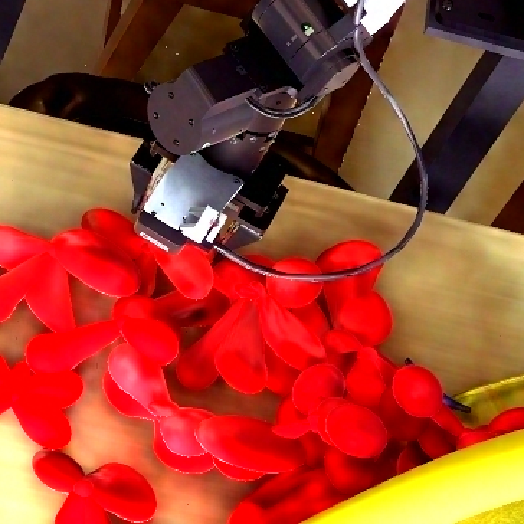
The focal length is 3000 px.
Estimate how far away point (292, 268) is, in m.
2.433
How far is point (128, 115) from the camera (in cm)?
275.9
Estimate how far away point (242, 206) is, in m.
2.364
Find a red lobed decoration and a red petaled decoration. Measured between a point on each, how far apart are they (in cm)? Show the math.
Red lobed decoration: pixel (134, 500), depth: about 231.6 cm
Red petaled decoration: pixel (226, 432), depth: about 231.3 cm
Offset in the image plane: about 8.9 cm
Depth offset = 231.6 - 231.3 = 0.3 cm
Total distance = sqrt(offset in the image plane^2 + depth offset^2) = sqrt(8.9^2 + 0.3^2) = 8.9 cm
